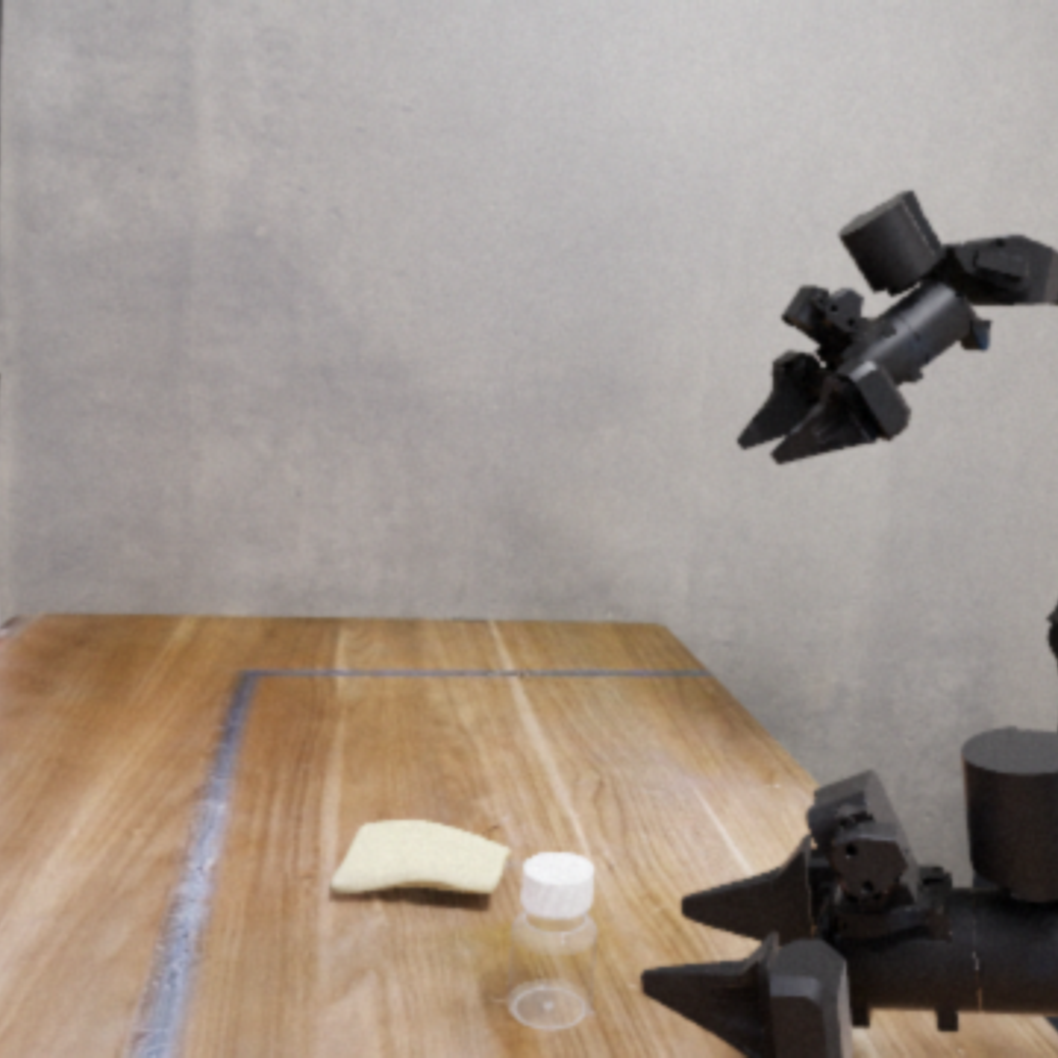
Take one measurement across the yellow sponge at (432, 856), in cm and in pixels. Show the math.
Physical size ≈ 10.3 cm
Edge pixels: (347, 856), (507, 856)
Apparent size = 507 - 347 = 160 px
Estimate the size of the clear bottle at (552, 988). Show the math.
Physical size ≈ 5.8 cm
Edge pixels: (552, 916), (552, 1027)
Apparent size = 1027 - 916 = 111 px
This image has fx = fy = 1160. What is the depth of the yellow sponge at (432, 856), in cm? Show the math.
Depth = focal length · physical size / apparent size = 1160 · 10.3 / 160 = 74.7 cm
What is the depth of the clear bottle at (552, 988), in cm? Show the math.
Depth = focal length · physical size / apparent size = 1160 · 5.8 / 111 = 60.6 cm
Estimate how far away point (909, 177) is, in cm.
145.8
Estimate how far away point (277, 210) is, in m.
1.31
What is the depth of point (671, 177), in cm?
139.7
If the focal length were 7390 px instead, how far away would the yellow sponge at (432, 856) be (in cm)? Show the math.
Depth = focal length · physical size / apparent size = 7390 · 10.3 / 160 = 475.7 cm
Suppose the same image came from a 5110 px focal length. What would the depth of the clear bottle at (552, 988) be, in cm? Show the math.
Depth = focal length · physical size / apparent size = 5110 · 5.8 / 111 = 267.0 cm
